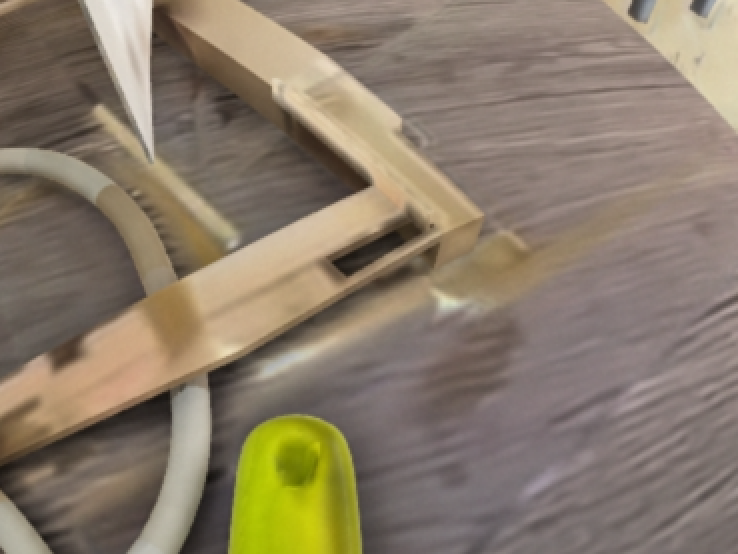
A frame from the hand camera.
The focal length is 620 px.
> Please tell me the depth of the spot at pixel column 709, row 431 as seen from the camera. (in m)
0.145 metres from the camera.
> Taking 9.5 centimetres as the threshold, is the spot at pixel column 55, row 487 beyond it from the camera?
Yes.
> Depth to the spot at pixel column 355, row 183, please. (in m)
Estimated at 0.177 metres.
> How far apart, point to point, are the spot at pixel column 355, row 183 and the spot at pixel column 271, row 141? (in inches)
About 1.4 inches.
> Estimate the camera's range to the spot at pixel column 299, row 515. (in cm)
Approximately 10.0 centimetres.
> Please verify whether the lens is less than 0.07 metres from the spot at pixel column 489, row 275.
No.
